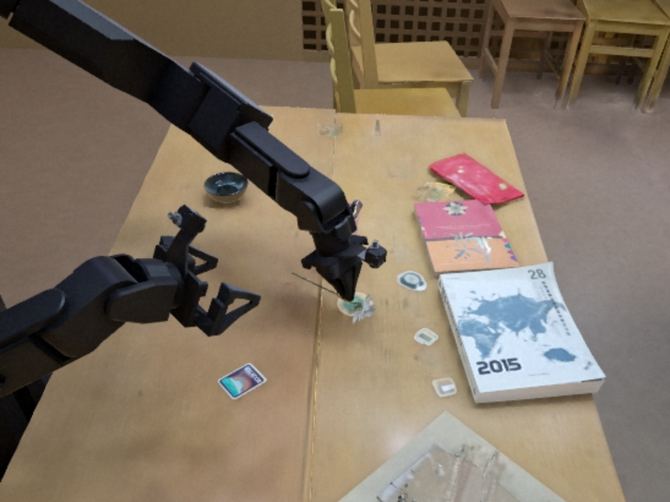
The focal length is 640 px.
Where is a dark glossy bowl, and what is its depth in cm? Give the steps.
Location: (219, 191)
Edge pixels: (204, 187), (247, 187)
Size in pixels = 247 − 204 = 43 px
Actual size ≈ 8.7 cm
Depth = focal length × actual size / size in pixels = 640 × 8.7 / 43 = 129.5 cm
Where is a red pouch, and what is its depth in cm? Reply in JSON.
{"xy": [470, 173], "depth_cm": 148.0}
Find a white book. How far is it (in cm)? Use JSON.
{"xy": [527, 328], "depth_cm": 107.4}
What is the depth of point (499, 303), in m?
1.119
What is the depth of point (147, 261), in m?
0.756
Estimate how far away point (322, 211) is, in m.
0.980
